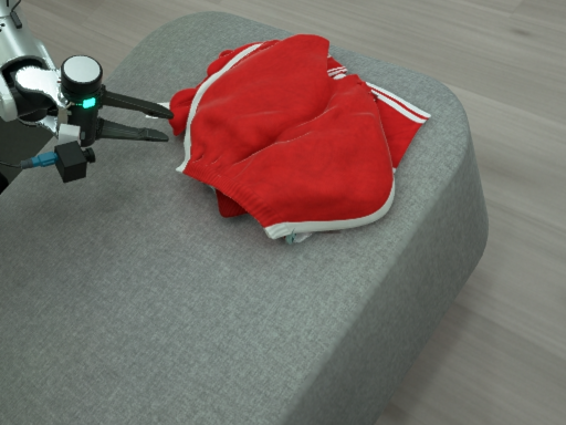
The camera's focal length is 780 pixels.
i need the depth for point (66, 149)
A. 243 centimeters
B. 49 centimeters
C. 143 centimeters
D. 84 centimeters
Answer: D.
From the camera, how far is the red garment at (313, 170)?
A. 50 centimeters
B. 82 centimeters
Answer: B.
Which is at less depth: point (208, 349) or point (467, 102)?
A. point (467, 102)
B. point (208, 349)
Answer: B.
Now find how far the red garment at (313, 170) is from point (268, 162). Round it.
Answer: 5 centimeters
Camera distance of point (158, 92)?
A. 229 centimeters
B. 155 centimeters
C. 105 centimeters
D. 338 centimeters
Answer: C.
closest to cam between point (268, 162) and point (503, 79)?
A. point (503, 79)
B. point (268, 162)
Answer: B.
